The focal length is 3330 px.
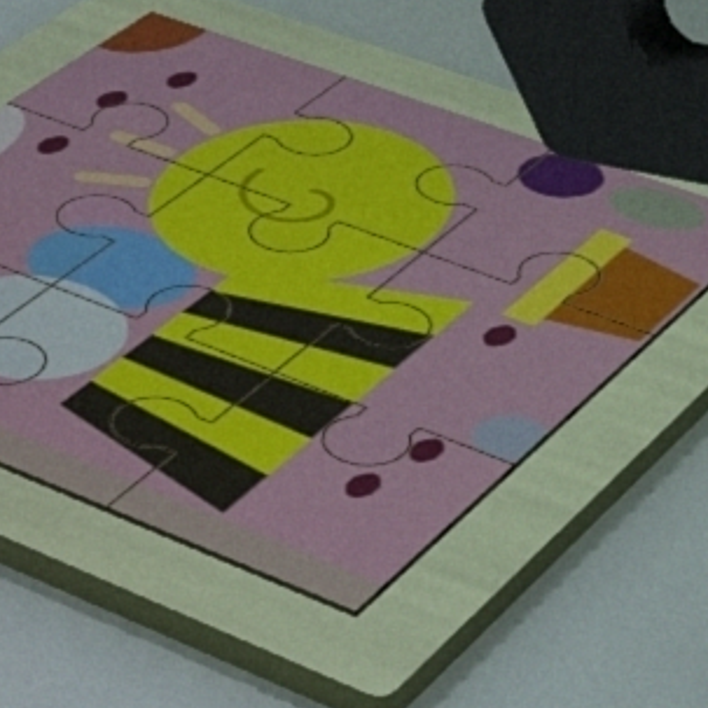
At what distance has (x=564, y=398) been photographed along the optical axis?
1.142 ft

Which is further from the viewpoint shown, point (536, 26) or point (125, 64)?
point (125, 64)

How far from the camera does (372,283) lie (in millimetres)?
366

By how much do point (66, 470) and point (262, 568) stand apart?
0.026 meters

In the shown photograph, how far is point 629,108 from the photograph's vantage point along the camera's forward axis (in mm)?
255

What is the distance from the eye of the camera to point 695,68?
0.818 ft

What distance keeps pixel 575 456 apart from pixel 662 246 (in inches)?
1.70

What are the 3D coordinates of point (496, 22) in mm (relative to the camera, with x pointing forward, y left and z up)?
(261, -11, 26)

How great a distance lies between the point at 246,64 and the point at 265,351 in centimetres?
6.5

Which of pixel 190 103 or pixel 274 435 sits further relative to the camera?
pixel 190 103

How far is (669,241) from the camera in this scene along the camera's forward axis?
376 mm

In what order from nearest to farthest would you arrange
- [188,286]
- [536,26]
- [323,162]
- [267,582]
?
[536,26] < [267,582] < [188,286] < [323,162]

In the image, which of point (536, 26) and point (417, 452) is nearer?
point (536, 26)

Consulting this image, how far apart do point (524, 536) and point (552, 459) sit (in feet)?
0.046

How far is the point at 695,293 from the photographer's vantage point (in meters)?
0.366

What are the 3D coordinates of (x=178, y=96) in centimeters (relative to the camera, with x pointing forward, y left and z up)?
(40.1, 2.1, 3.1)

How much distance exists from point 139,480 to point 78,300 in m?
0.035

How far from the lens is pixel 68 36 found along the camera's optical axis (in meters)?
0.415

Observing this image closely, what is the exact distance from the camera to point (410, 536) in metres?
0.327

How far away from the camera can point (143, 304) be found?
1.185 feet

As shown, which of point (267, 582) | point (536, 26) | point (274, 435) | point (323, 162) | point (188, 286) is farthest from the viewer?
point (323, 162)

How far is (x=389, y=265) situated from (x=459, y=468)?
0.040 m

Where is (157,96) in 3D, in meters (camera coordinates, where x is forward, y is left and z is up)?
(0.401, 0.024, 0.031)
